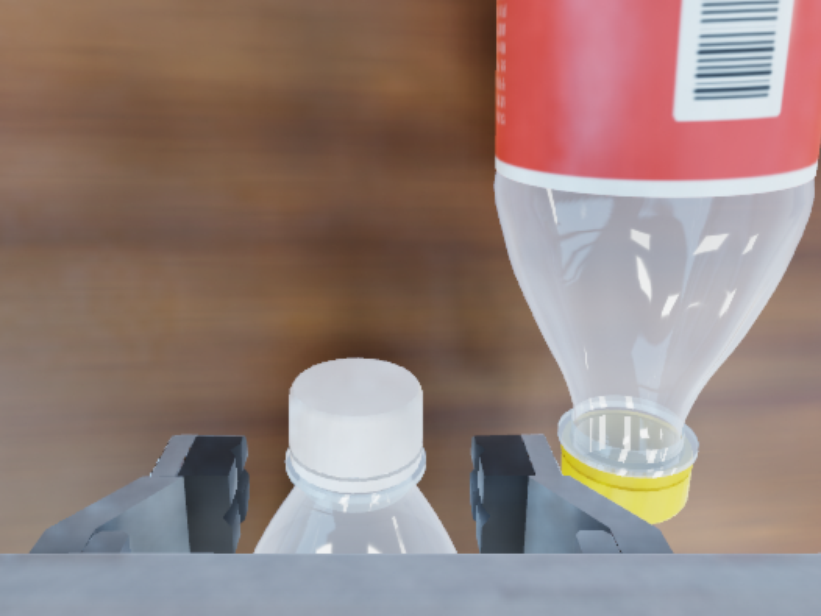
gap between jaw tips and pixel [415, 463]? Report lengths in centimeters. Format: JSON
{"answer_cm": 1.6}
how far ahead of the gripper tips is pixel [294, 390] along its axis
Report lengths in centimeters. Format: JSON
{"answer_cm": 1.2}
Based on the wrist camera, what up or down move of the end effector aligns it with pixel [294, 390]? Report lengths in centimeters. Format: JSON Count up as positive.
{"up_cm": 1.0}
